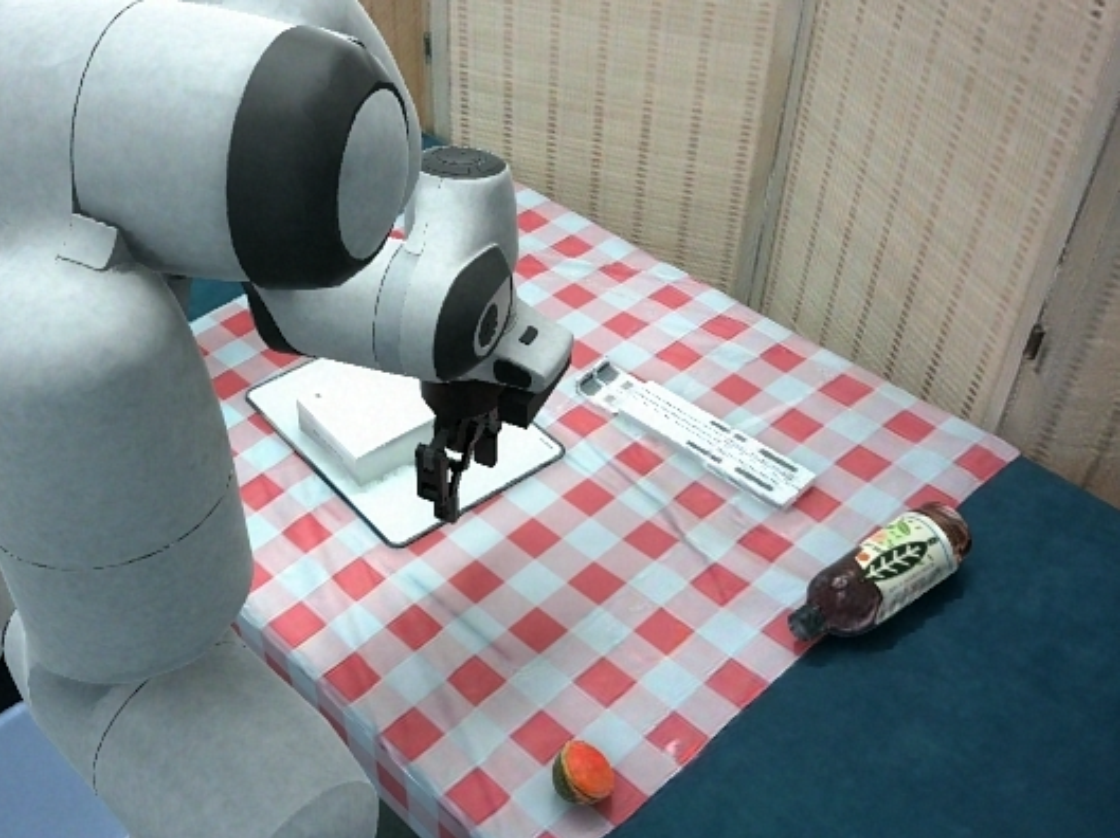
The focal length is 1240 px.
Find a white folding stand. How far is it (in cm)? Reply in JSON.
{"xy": [765, 464], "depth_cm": 128.6}
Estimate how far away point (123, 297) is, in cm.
47.1
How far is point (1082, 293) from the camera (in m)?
1.23
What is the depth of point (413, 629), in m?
1.16
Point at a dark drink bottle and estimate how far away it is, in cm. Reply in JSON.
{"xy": [898, 547], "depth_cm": 112.6}
